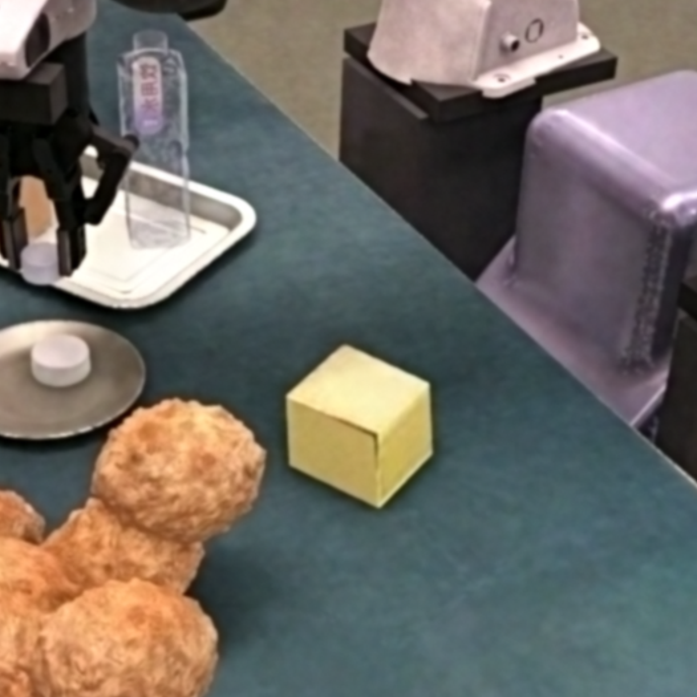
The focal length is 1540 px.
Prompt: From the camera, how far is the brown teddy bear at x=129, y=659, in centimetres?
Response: 69.0

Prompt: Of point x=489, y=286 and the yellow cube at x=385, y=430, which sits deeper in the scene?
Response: point x=489, y=286

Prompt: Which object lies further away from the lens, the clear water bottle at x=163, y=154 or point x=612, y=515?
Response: clear water bottle at x=163, y=154

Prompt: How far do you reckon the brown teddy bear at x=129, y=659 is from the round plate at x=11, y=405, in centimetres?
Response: 38.4

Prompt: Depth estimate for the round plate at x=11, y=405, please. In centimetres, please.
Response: 103.6

